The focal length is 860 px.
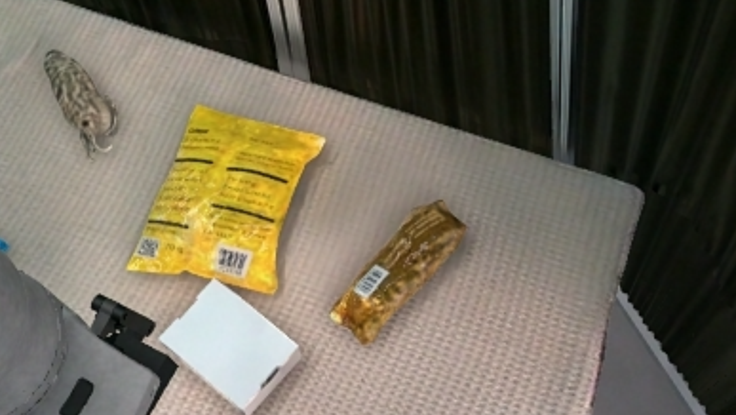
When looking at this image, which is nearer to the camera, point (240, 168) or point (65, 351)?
point (65, 351)

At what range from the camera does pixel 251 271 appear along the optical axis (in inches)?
39.58

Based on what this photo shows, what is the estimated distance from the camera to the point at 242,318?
0.961 metres

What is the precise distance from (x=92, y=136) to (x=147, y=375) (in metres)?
0.706

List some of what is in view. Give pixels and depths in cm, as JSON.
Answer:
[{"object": "white box", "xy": [227, 335], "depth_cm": 95.3}, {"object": "yellow snack bag", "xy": [215, 233], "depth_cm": 100.1}, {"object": "shiny golden-brown packet", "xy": [354, 309], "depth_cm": 96.7}]

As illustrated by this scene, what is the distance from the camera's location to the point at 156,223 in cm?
102.1

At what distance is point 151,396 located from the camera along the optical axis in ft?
1.552

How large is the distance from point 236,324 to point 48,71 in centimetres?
46.3

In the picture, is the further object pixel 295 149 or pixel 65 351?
pixel 295 149

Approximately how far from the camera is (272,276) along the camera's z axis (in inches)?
39.69

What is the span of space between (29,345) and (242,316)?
535 mm

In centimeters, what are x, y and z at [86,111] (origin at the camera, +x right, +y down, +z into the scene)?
(-36.6, -12.4, 110.0)

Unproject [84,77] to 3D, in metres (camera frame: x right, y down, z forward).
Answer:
(-0.378, -0.173, 1.126)

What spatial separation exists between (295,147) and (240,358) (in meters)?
0.280

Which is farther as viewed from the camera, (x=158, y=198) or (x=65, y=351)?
(x=158, y=198)

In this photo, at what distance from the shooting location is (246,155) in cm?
105.1

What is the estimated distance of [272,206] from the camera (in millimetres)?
1029

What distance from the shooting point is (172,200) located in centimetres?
102.1
